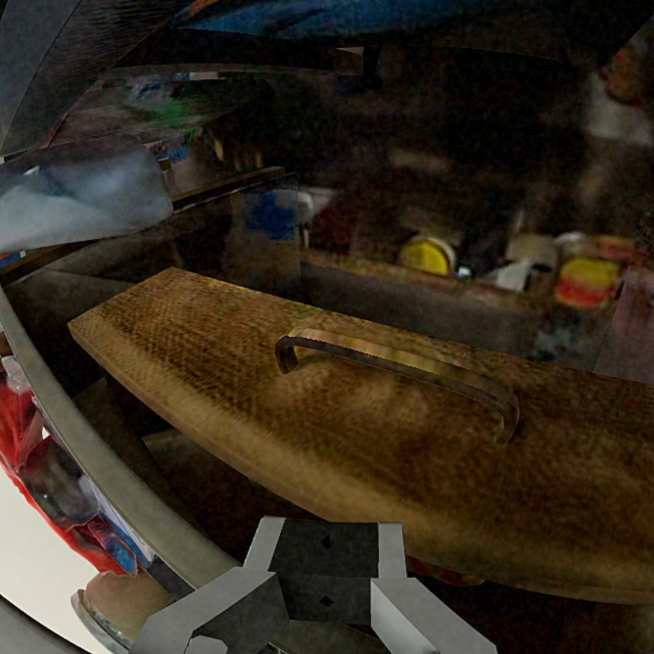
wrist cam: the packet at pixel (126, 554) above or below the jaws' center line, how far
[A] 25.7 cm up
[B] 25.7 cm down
[B] 25.7 cm down

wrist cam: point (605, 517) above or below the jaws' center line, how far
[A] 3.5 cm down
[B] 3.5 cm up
[A] 3.5 cm down

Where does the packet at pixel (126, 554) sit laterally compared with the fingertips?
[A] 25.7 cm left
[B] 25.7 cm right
[A] 25.7 cm left

